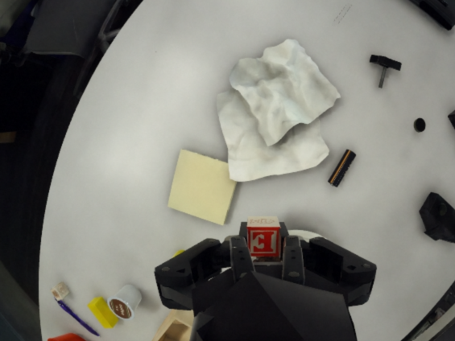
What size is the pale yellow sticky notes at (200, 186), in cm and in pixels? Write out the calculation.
Actual size ~ 7.7 cm
Opposite edges: (173, 178), (232, 196)
Size in the image = sqrt((232 - 173)**2 + (196 - 178)**2) = 62 px
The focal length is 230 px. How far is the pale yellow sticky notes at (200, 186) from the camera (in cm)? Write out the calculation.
Depth = focal length * actual size / size in the image = 230 * 7.7 / 62 = 28.6 cm
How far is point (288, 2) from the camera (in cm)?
23.4
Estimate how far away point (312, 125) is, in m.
0.264
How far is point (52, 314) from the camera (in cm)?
35.2
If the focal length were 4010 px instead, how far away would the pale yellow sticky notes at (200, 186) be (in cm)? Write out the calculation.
Depth = focal length * actual size / size in the image = 4010 * 7.7 / 62 = 498.0 cm
